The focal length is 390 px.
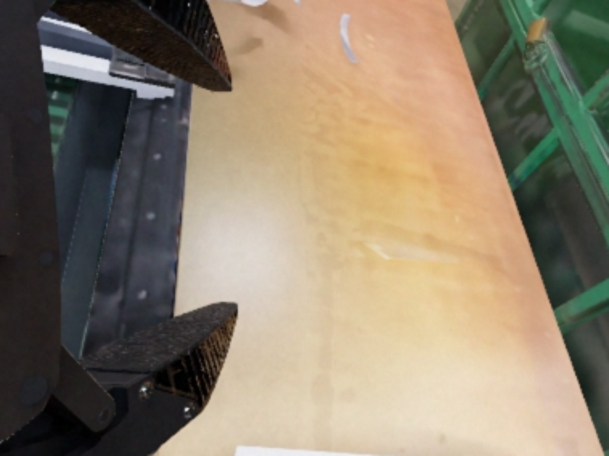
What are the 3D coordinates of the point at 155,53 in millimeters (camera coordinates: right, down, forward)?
(-45, -59, 156)

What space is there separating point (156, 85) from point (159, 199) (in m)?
0.087

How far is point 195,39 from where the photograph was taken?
148 millimetres

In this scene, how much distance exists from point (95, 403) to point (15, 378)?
3.8 cm

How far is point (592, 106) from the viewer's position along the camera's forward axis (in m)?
0.428

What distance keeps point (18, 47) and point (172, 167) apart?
7.71 inches

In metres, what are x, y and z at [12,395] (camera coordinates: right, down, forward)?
(-0.043, 0.027, 0.075)

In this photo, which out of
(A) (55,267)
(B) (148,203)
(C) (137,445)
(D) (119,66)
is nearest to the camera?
(A) (55,267)

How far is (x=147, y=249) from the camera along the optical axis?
0.772 feet

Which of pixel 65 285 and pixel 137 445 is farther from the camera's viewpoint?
pixel 65 285

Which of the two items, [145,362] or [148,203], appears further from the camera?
[148,203]

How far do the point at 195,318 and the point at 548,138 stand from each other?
51.9 centimetres

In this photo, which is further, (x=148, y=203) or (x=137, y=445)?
(x=148, y=203)

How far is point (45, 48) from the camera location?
0.942ft

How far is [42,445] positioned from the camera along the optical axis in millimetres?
102

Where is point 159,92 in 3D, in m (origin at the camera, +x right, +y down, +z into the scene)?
(-0.085, -0.088, 0.300)

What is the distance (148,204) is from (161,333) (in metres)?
0.112

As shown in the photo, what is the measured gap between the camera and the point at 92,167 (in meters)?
0.315

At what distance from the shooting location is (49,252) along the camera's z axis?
81 millimetres

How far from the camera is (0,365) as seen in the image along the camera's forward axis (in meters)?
0.074

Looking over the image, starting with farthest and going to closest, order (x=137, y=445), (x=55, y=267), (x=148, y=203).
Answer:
1. (x=148, y=203)
2. (x=137, y=445)
3. (x=55, y=267)

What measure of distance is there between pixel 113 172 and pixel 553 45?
575 millimetres

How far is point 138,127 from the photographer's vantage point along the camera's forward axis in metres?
0.289
